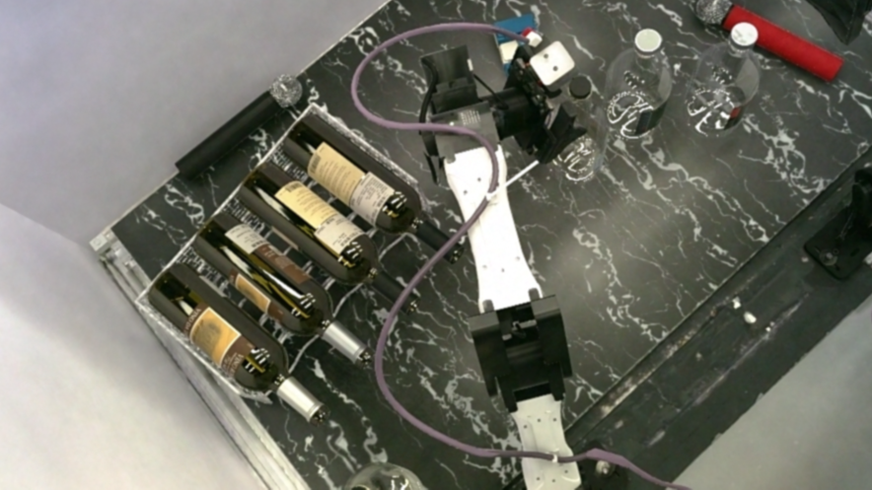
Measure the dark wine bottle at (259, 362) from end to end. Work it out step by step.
True size ≈ 29.6 cm
Opposite edges: (158, 275), (325, 420)
Size in pixels = sqrt((325 - 158)^2 + (420 - 275)^2) = 221 px
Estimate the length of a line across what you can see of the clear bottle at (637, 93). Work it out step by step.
True size ≈ 8.8 cm
Opposite edges: (604, 89), (667, 98)
Size in pixels = sqrt((667 - 604)^2 + (98 - 89)^2) = 64 px
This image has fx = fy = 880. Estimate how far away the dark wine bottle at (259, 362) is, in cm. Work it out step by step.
Distance = focal length * true size / size in pixels = 880 * 29.6 / 221 = 117.9 cm
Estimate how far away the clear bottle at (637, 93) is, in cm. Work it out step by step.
Distance = focal length * true size / size in pixels = 880 * 8.8 / 64 = 121.0 cm
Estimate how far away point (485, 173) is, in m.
0.92
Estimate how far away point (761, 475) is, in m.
1.18
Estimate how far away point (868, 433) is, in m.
1.18
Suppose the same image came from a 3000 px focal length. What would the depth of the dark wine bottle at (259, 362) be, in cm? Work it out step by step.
Distance = focal length * true size / size in pixels = 3000 * 29.6 / 221 = 401.8 cm
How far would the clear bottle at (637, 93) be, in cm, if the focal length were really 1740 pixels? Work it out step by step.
Distance = focal length * true size / size in pixels = 1740 * 8.8 / 64 = 239.3 cm
